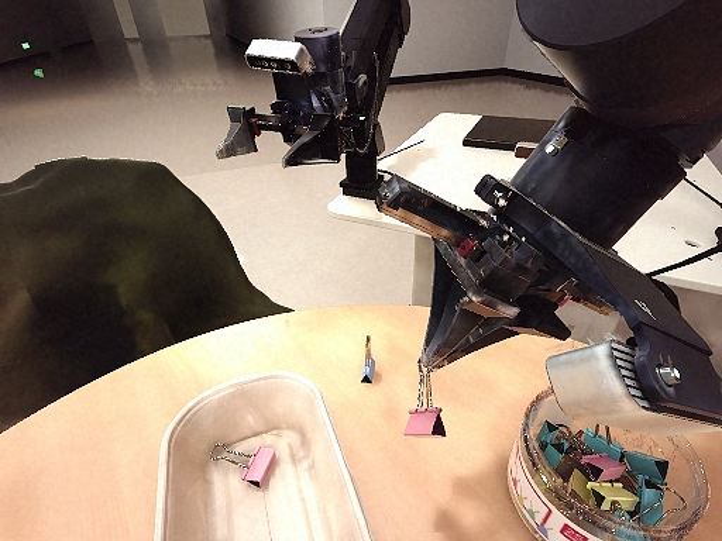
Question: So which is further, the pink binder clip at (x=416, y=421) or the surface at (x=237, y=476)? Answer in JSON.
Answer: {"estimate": "surface at (x=237, y=476)"}

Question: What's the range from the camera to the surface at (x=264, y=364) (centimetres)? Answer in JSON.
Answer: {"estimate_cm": 38.2}

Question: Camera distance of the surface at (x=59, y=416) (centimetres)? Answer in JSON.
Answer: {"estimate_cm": 33.7}

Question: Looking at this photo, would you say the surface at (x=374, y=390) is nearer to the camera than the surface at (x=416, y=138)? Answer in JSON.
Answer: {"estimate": true}

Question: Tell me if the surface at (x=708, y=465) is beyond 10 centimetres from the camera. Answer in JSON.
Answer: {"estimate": true}

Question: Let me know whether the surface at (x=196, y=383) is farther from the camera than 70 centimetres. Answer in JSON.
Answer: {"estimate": false}

